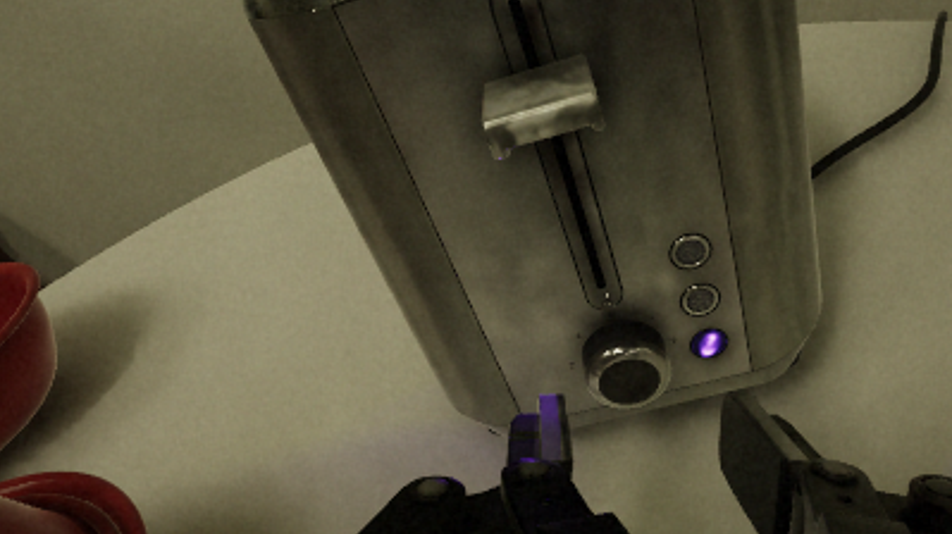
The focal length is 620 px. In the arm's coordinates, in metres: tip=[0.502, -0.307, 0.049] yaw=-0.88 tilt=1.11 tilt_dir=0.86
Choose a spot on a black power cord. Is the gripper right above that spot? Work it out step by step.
Black power cord: at (934, 65)
Going straight down, the gripper lands at: (674, 529)
Offset right in the image ≈ 0.185 m
Offset up in the image ≈ 0.226 m
Image right, in the arm's axes = (cos(yaw), sin(yaw)) = (cos(-0.88), sin(-0.88)) = (0.637, -0.771)
Image up, in the arm's axes = (-sin(yaw), cos(yaw)) = (0.771, 0.637)
Move = offset right × image right + offset up × image up = 0.185 × (0.637, -0.771) + 0.226 × (0.771, 0.637) = (0.292, 0.001) m
New position = tip + move = (0.502, -0.307) + (0.292, 0.001) = (0.794, -0.306) m
Length of the move = √(0.292² + 0.001²) = 0.292 m
Lined up (within 0.02 m)? 0.292 ≥ 0.02, so no
